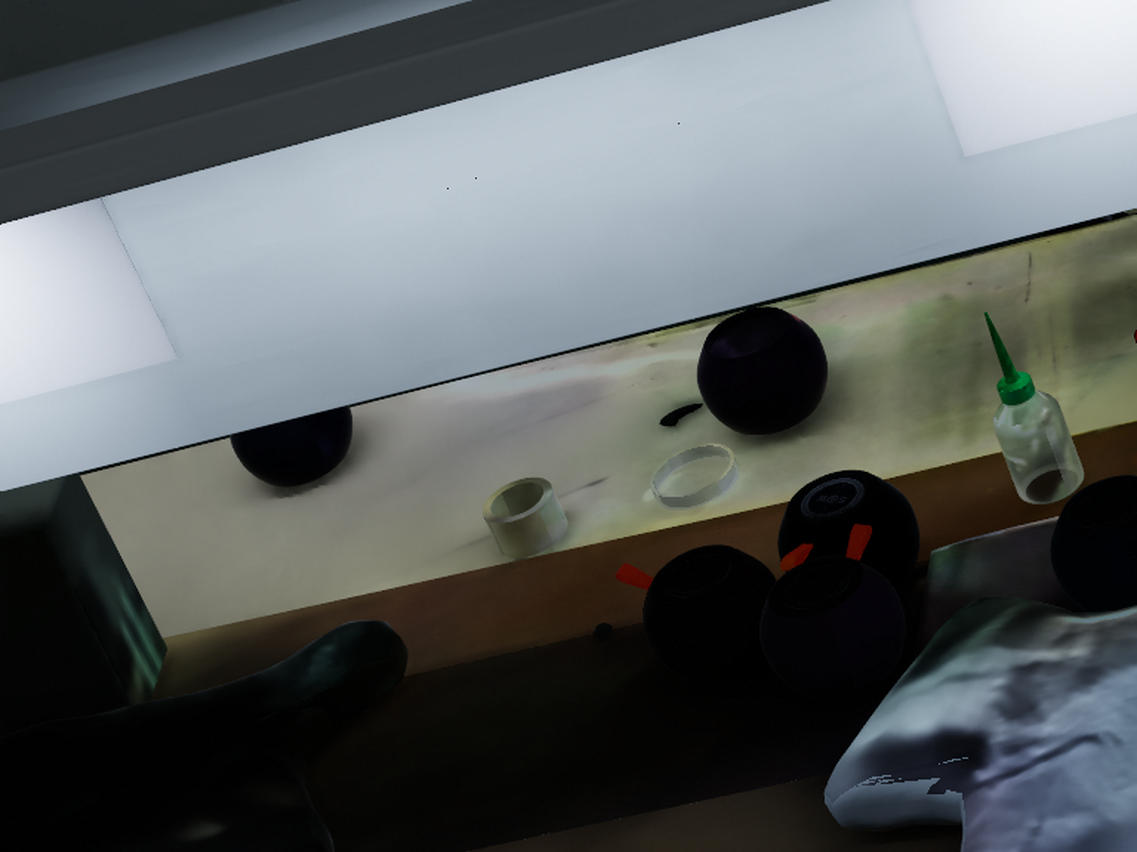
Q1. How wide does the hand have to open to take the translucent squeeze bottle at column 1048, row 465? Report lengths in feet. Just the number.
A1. 0.2

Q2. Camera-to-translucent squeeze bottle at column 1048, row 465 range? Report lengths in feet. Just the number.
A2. 13.4

